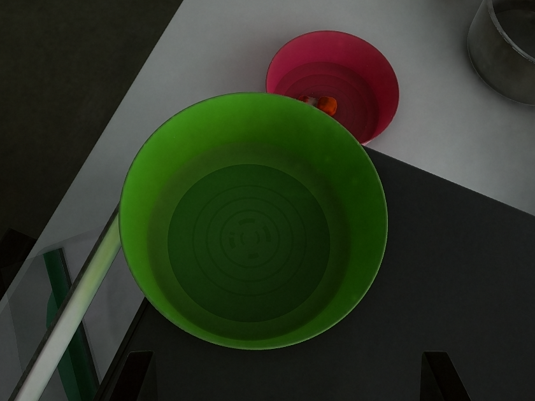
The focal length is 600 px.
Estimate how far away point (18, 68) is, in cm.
140.4
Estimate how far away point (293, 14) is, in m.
0.621
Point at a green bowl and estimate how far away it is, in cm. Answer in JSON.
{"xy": [331, 261], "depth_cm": 30.9}
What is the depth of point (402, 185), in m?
0.331
